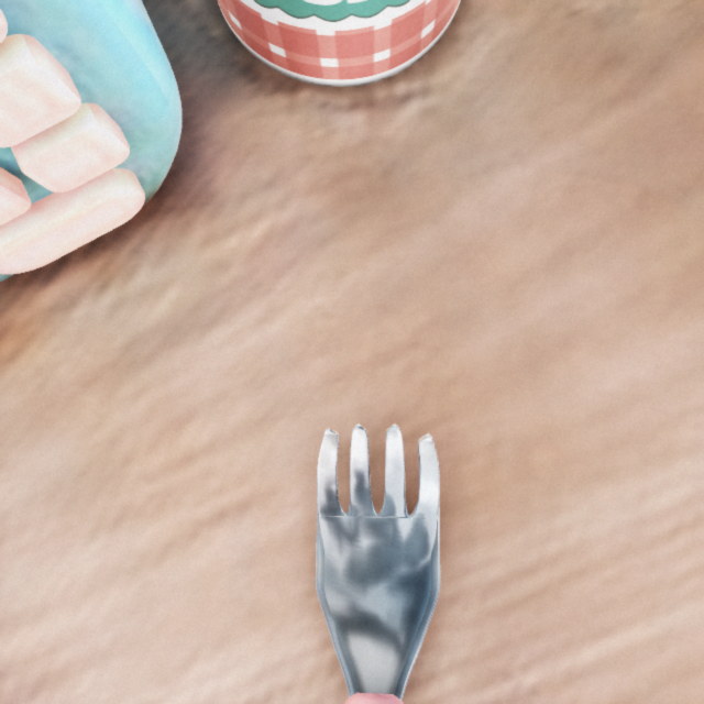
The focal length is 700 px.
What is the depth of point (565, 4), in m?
0.18
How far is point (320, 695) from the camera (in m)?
0.17
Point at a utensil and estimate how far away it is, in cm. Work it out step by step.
Pixel: (382, 557)
Opposite edges: (315, 563), (439, 563)
Apparent size = 439 - 315 = 124 px
Actual size: about 2.5 cm
Distance from the camera = focal length * actual size / apparent size = 700 * 2.5 / 124 = 14.1 cm
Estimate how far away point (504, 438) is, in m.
0.17
